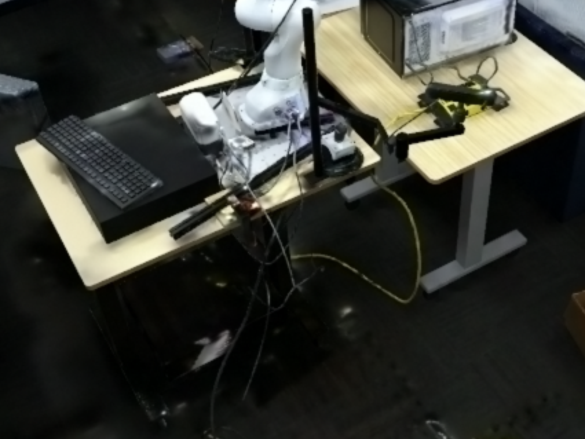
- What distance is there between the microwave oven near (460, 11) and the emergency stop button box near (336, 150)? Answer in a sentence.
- The distance separating the microwave oven near (460, 11) and the emergency stop button box near (336, 150) is roughly 0.65 metres.
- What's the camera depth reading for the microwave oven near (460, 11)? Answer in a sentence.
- The distance from the camera to the microwave oven near (460, 11) comes out to 2.70 metres.
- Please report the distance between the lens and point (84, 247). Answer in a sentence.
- Seen from the camera, point (84, 247) lies at a depth of 2.42 metres.
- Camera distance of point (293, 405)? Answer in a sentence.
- The camera sees point (293, 405) at a depth of 2.99 metres.
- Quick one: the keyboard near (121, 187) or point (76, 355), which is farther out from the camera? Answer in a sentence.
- Out of point (76, 355) and the keyboard near (121, 187), the one further from the camera is point (76, 355).
